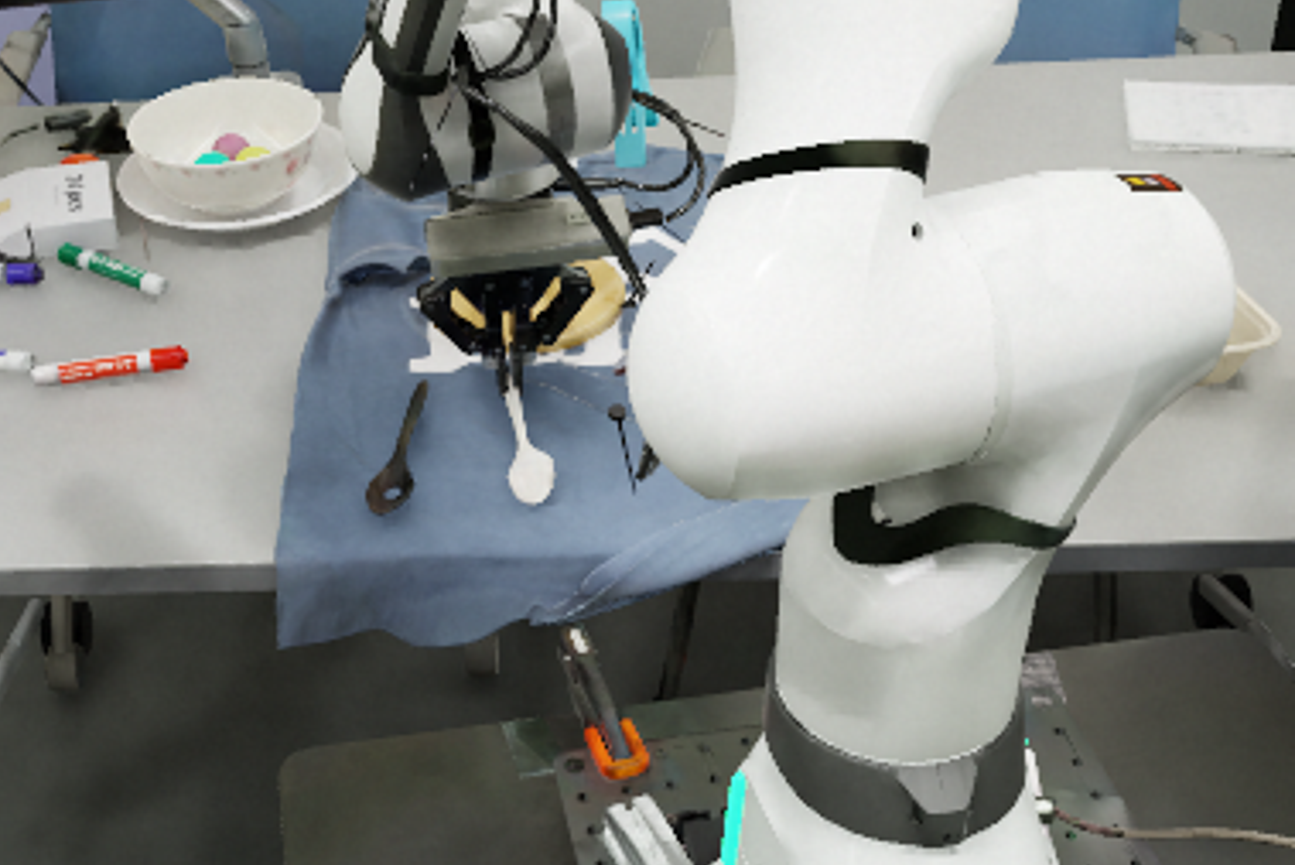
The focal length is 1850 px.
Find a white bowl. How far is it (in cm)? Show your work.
Pixel: (155, 135)
Endpoints: (130, 145), (316, 145)
Span in the image = 316 - 130 = 186 px
True span ≈ 17.7 cm
Depth = focal length · true span / span in the image = 1850 · 17.7 / 186 = 176.0 cm
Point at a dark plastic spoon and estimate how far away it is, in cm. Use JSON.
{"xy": [394, 463], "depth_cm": 134.2}
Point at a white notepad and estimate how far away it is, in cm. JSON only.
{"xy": [1211, 131], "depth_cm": 168.9}
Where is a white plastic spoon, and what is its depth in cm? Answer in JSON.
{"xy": [531, 483], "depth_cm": 129.9}
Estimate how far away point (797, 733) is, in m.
0.849
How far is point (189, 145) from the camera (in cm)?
175.4
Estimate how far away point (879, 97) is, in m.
0.695
